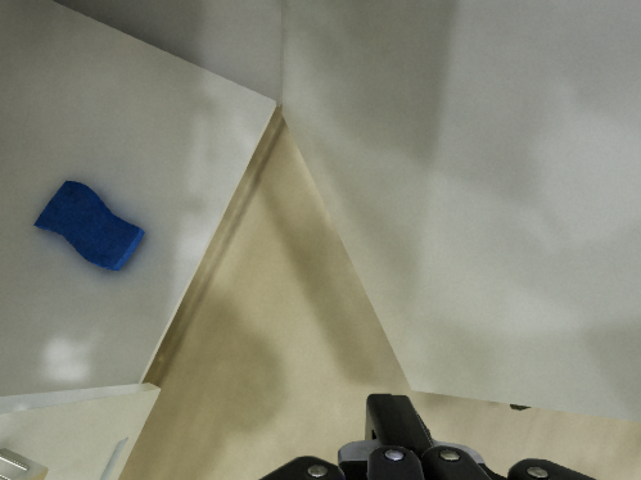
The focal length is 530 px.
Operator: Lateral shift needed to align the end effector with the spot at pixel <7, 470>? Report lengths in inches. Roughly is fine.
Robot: Estimate: 7 in left.
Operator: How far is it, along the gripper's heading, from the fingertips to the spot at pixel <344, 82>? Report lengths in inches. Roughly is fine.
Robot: About 13 in along the axis.
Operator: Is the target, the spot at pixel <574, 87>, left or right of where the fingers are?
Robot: Right, judging by the image.
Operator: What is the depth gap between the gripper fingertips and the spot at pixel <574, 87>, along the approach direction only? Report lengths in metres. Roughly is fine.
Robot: 0.07 m or so.
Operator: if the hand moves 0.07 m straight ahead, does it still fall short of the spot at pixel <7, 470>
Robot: yes
